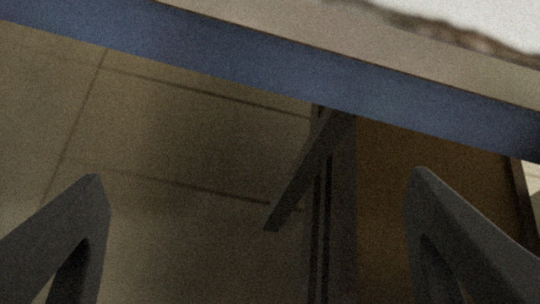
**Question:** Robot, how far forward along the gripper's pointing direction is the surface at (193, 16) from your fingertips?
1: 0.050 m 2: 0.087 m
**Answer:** 2: 0.087 m

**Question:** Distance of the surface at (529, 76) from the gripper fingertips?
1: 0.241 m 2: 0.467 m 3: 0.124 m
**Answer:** 3: 0.124 m

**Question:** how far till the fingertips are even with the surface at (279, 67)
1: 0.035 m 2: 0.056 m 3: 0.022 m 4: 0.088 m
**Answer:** 4: 0.088 m

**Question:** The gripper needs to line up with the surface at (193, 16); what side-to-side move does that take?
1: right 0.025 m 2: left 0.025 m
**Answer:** 2: left 0.025 m

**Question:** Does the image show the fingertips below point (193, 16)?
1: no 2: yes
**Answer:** 2: yes

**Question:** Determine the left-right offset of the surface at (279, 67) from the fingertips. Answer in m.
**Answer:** Right 0.008 m

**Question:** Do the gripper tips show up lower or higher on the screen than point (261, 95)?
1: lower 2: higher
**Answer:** 1: lower

